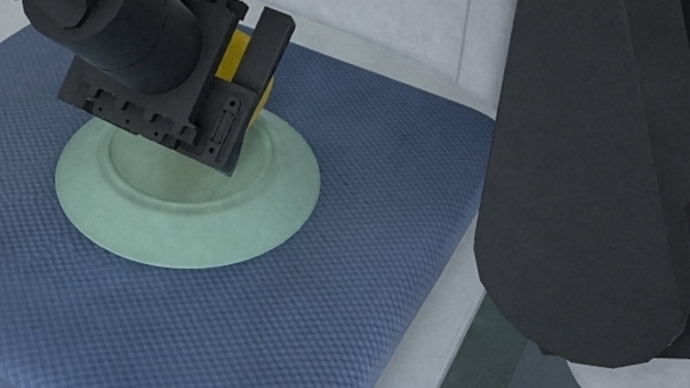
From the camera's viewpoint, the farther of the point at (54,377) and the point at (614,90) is the point at (54,377).
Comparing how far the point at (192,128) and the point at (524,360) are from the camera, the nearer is the point at (192,128).
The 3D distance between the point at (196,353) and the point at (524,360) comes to 1.327 m.
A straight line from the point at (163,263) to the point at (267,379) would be 0.115 m long.
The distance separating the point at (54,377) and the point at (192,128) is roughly 0.173 m.
